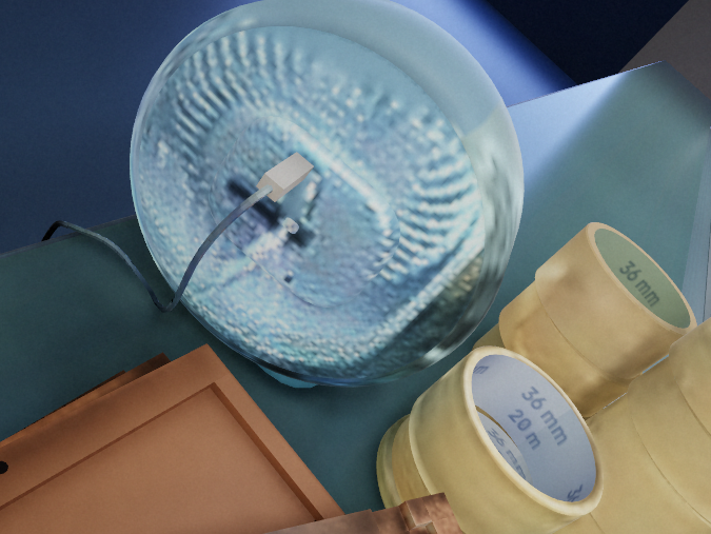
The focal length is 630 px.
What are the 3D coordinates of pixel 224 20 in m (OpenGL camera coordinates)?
(-0.047, 0.088, -0.226)

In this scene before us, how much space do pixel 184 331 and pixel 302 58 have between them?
5.58 inches

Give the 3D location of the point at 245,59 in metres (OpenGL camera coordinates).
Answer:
(-0.039, 0.074, -0.225)

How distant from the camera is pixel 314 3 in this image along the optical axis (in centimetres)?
21.6

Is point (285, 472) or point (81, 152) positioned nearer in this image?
point (285, 472)

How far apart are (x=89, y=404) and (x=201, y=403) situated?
4.1 cm

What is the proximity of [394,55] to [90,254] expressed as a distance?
0.172 meters

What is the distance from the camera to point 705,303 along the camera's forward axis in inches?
31.38

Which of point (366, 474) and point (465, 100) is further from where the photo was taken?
point (366, 474)

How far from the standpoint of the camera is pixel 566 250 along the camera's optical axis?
370 mm

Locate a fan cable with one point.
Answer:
[259, 196]

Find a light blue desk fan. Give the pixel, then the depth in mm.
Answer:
(362, 101), 216 mm

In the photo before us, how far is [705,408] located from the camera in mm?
279

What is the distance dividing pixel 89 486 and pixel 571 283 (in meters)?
0.265

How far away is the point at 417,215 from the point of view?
22.6cm

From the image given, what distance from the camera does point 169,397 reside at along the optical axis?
221mm

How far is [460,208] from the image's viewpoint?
0.728ft

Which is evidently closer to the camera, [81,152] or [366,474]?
[366,474]

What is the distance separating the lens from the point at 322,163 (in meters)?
0.223

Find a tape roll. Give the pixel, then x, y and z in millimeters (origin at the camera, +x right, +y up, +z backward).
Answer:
(581, 277), at (125, -6, -349)
